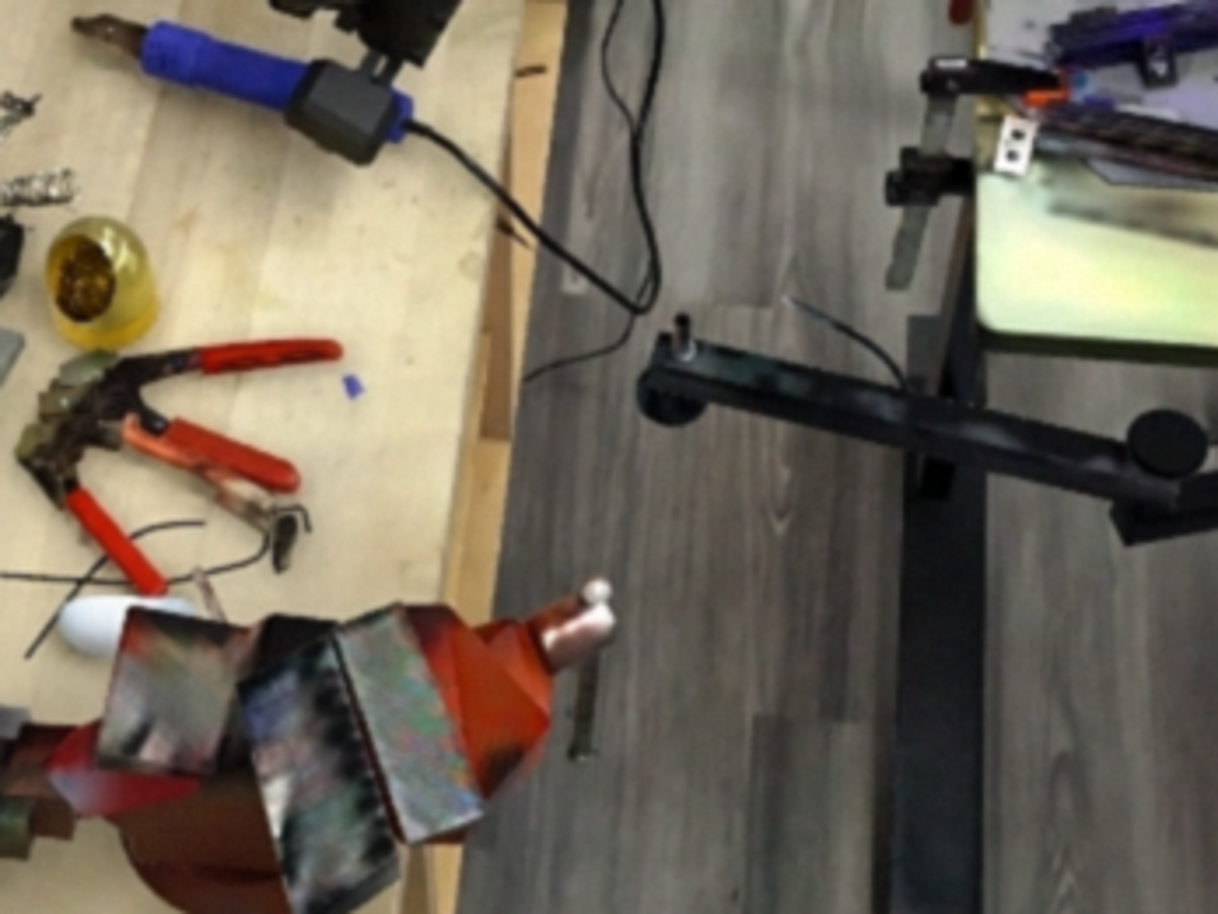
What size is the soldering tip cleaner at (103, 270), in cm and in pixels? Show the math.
True size ≈ 8.2 cm
Edges: (103, 217), (103, 349)
Size in the image = 349 - 217 = 132 px
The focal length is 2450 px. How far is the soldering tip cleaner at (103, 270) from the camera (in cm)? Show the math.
Distance from the camera = focal length · true size / size in the image = 2450 · 8.2 / 132 = 152.2 cm
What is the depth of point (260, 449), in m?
1.439
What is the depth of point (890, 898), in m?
2.150
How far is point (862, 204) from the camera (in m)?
2.743
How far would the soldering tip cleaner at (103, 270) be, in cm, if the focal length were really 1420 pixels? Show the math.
Distance from the camera = focal length · true size / size in the image = 1420 · 8.2 / 132 = 88.2 cm
